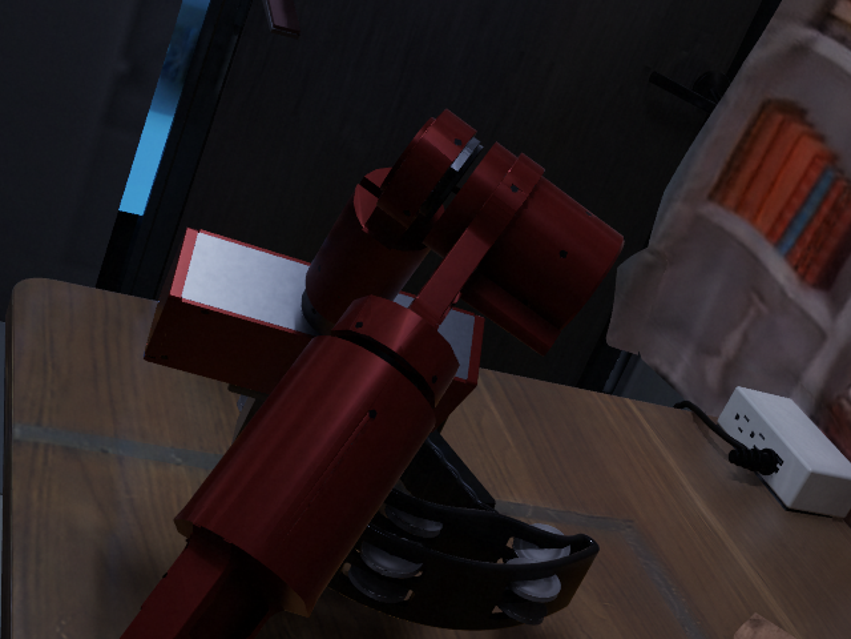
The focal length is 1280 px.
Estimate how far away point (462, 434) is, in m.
1.03
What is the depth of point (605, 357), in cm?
275.8
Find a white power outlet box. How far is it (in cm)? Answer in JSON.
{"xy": [795, 478], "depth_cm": 113.7}
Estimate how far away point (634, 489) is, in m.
1.06
